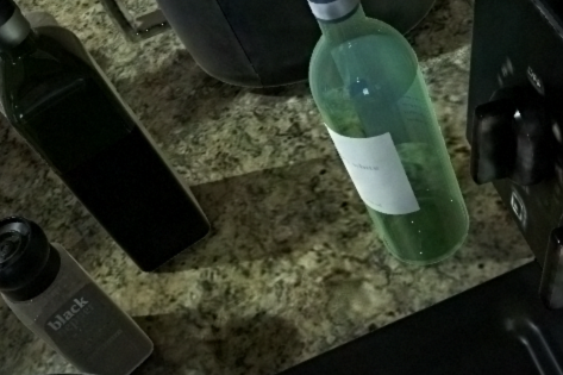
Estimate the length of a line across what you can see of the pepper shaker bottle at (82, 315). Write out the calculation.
True size ≈ 5.5 cm
Endpoints: (51, 346), (107, 292)
Size in pixels = √((107 − 51)² + (346 − 292)²) = 78 px
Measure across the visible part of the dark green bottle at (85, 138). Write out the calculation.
True size ≈ 7.6 cm
Endpoints: (48, 166), (129, 106)
Size in pixels = √((129 − 48)² + (166 − 106)²) = 101 px
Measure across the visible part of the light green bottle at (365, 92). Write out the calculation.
True size ≈ 7.2 cm
Endpoints: (317, 108), (422, 74)
Size in pixels = √((422 − 317)² + (108 − 74)²) = 110 px
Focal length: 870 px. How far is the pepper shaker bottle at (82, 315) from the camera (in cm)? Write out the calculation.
Distance from the camera = focal length × true size ÷ size in pixels = 870 × 5.5 ÷ 78 = 61.3 cm
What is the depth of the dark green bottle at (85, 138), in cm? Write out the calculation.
Distance from the camera = focal length × true size ÷ size in pixels = 870 × 7.6 ÷ 101 = 65.5 cm
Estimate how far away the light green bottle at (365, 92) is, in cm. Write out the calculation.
Distance from the camera = focal length × true size ÷ size in pixels = 870 × 7.2 ÷ 110 = 56.9 cm
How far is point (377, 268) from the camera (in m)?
0.703
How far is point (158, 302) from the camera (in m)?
0.748
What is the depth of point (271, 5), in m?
0.771
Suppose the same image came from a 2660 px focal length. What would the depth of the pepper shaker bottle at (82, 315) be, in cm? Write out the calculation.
Distance from the camera = focal length × true size ÷ size in pixels = 2660 × 5.5 ÷ 78 = 187.6 cm
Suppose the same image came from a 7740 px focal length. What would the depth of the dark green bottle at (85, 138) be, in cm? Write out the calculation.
Distance from the camera = focal length × true size ÷ size in pixels = 7740 × 7.6 ÷ 101 = 582.4 cm
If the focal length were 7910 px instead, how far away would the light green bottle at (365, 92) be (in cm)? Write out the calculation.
Distance from the camera = focal length × true size ÷ size in pixels = 7910 × 7.2 ÷ 110 = 517.7 cm
